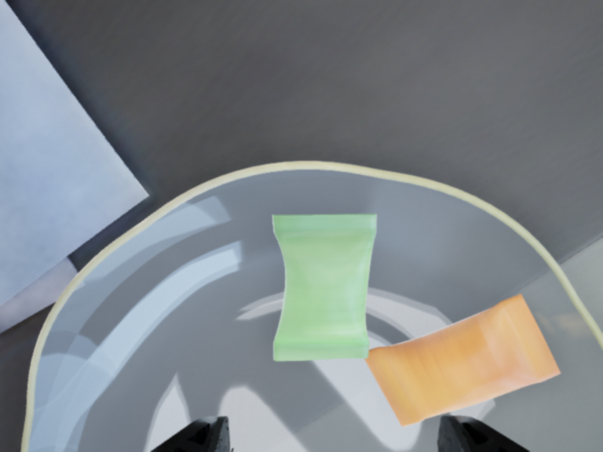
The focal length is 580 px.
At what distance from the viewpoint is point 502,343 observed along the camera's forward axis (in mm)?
149

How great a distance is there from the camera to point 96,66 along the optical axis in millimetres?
157

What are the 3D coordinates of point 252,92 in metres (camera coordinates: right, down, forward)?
(-0.013, -0.037, 0.158)

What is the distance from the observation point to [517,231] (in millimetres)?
136

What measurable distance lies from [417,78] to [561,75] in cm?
3.9

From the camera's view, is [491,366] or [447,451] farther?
[491,366]

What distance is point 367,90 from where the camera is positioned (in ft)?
0.518

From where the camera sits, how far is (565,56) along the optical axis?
0.512 ft

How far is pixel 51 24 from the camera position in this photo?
0.155 m

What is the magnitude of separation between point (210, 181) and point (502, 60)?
0.283 feet

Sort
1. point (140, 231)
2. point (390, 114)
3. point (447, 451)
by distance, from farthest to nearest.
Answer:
point (390, 114)
point (140, 231)
point (447, 451)

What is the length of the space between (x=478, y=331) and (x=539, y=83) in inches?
2.73

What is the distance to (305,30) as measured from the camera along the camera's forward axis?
0.510ft

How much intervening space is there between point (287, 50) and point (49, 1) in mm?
65

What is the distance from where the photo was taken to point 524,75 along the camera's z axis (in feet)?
0.515

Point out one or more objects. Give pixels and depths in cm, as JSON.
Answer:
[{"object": "orange candy", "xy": [446, 355], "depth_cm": 15.1}, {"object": "green candy", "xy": [334, 312], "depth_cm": 15.0}]

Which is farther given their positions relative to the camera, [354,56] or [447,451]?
[354,56]

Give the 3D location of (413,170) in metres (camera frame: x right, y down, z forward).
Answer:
(0.031, -0.016, 0.162)
